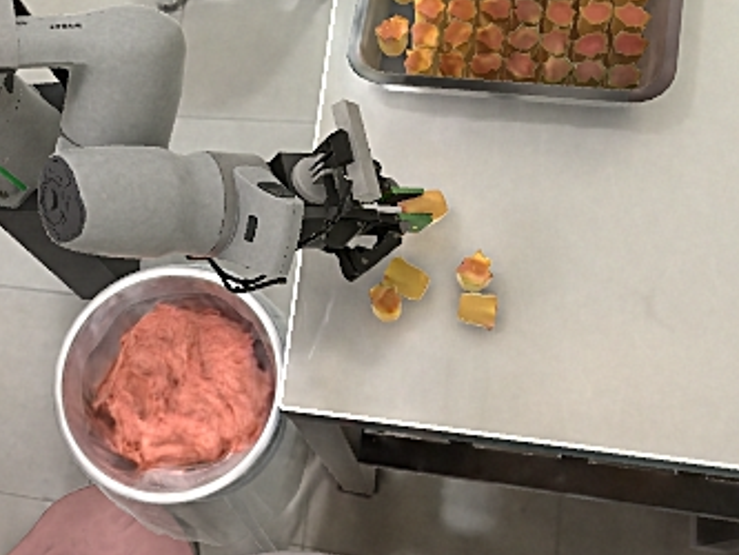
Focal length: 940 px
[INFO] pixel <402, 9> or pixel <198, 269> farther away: pixel <198, 269>
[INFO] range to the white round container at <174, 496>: 107.9 cm
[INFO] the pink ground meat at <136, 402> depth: 115.6 cm
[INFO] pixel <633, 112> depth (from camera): 96.6 cm
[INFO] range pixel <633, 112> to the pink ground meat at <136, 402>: 64.6 cm
